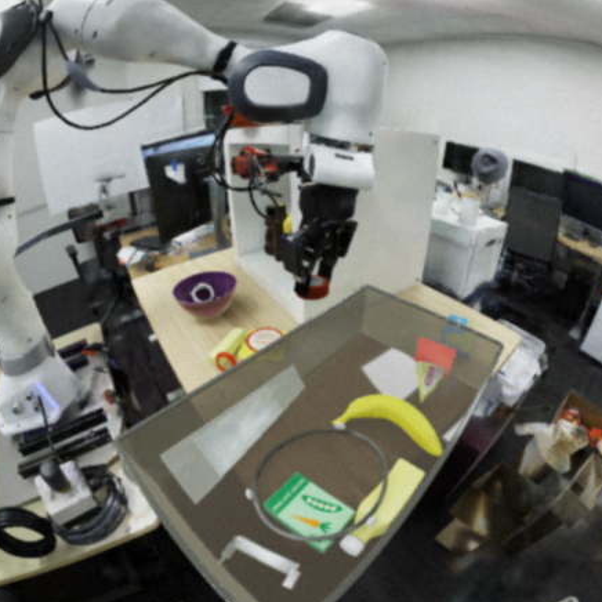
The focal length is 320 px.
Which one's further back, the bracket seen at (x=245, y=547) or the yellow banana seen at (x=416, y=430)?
yellow banana

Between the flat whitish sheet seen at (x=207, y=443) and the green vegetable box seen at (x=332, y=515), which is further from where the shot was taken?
flat whitish sheet

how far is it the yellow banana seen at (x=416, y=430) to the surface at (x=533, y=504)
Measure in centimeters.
73.8

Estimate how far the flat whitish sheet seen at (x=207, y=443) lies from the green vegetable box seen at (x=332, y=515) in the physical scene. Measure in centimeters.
19.1

